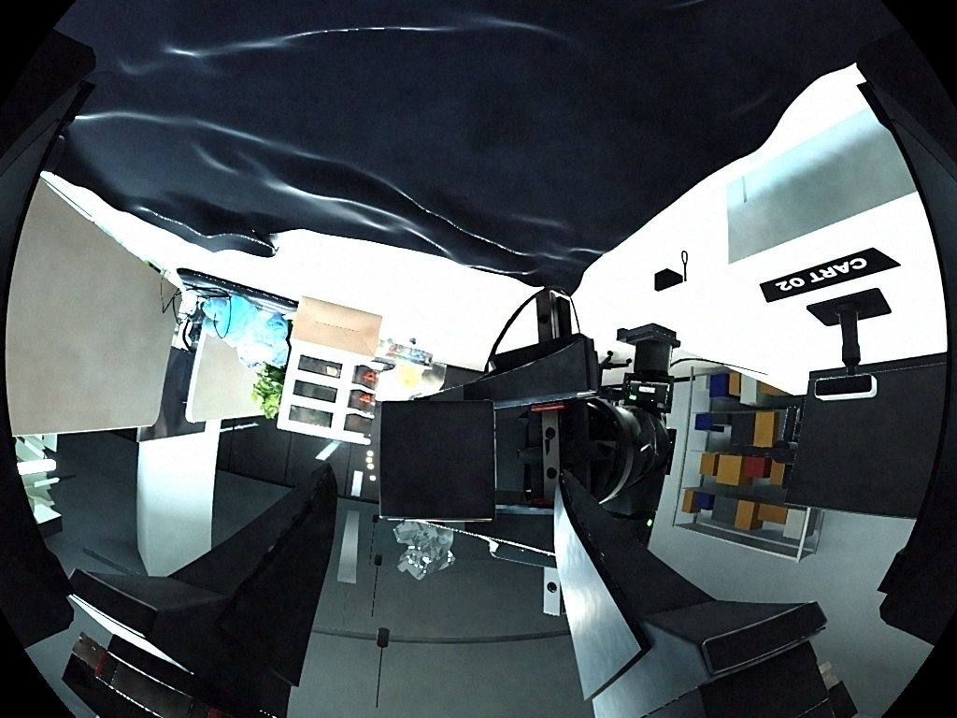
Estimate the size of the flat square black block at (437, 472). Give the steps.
Actual size ~ 3.9 cm
Endpoints: (437, 400), (437, 520)
Size in the image = 520 - 400 = 120 px
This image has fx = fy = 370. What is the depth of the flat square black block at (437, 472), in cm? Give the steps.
Distance = focal length * actual size / size in the image = 370 * 3.9 / 120 = 12.0 cm
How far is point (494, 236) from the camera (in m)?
0.33
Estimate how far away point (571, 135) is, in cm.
19.2
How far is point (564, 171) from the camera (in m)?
0.23
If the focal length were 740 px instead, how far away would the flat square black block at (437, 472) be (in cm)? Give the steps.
Distance = focal length * actual size / size in the image = 740 * 3.9 / 120 = 24.1 cm
